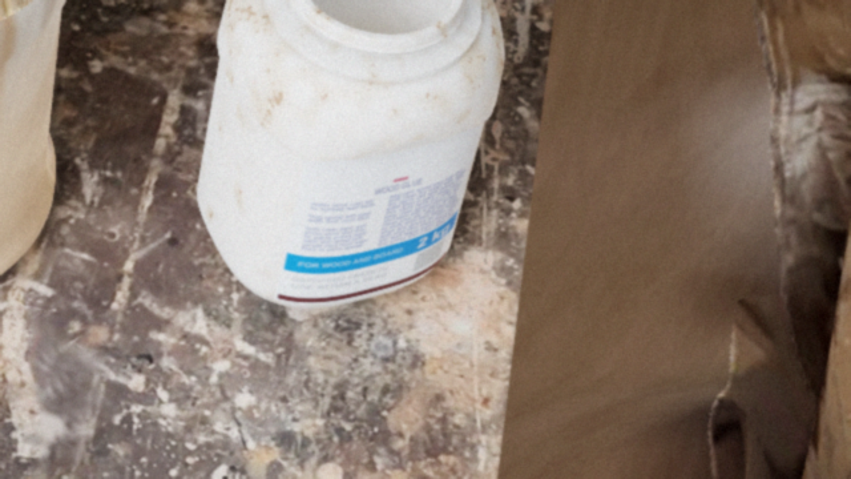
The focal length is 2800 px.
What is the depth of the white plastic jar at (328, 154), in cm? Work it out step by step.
Actual span ≈ 13.4 cm
Endpoints: (203, 154), (475, 154)
Span in pixels = 475 − 203 = 272 px
Depth = focal length × actual span ÷ span in pixels = 2800 × 13.4 ÷ 272 = 137.9 cm
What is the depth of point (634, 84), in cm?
216.6
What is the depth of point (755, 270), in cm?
208.9
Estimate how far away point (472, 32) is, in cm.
130.0
